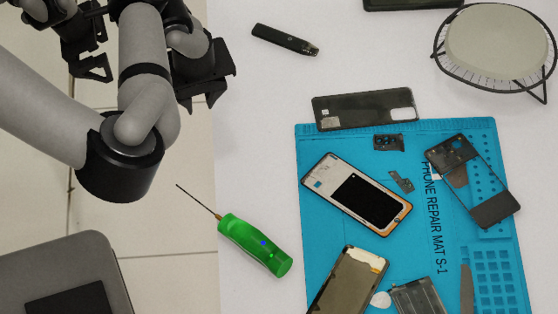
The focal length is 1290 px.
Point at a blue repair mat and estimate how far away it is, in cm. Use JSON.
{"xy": [431, 240], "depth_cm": 180.8}
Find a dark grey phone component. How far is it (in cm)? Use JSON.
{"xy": [404, 184], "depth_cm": 186.2}
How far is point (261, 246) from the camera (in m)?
1.77
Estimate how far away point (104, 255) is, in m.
2.46
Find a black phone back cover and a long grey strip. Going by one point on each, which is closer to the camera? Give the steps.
Black phone back cover: at (358, 112), depth ≈ 194.1 cm
Long grey strip: at (466, 307), depth ≈ 174.1 cm
Depths: 174.1 < 194.1
Closer to the camera: long grey strip
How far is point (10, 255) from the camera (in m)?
2.46
